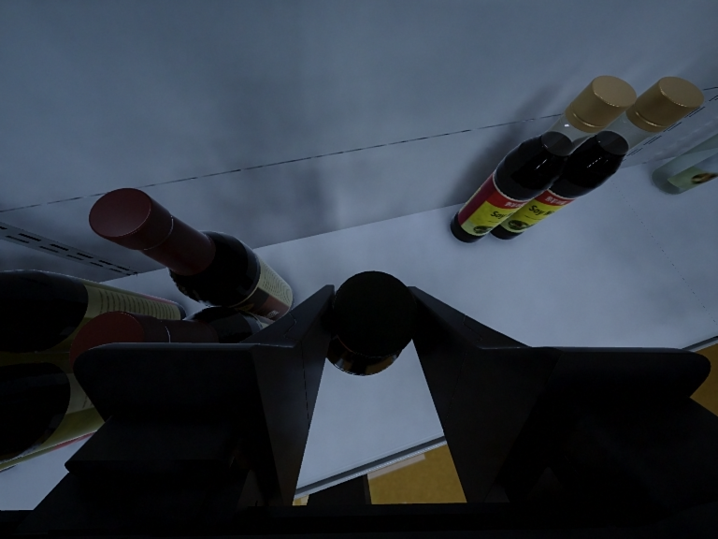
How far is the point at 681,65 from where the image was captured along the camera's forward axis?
9.84 inches

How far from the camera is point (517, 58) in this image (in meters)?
0.19

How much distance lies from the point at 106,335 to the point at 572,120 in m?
0.36

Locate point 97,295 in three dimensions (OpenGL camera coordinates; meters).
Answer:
(-0.252, -0.025, -0.216)

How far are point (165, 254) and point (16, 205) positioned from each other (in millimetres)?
190

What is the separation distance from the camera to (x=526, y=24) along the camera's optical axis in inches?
6.74

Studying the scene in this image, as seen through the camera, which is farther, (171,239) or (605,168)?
(605,168)

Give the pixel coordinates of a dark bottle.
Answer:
(211,260)

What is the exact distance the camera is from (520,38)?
179 mm

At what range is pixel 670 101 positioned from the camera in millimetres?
183

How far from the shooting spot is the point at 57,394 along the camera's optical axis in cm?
17.5

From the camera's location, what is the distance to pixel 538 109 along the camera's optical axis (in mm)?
255

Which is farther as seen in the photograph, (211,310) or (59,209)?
(59,209)

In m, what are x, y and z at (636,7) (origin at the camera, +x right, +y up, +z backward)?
(0.223, 0.211, -0.180)

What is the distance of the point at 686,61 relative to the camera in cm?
24.7

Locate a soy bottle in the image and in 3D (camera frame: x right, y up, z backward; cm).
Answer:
(495, 195), at (17.5, 9.5, -28.8)

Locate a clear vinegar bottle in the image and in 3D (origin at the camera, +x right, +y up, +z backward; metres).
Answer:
[685,164], at (0.606, 0.195, -0.416)

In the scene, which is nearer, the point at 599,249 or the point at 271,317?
the point at 271,317

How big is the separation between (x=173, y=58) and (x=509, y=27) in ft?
0.78

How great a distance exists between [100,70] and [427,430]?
454 millimetres
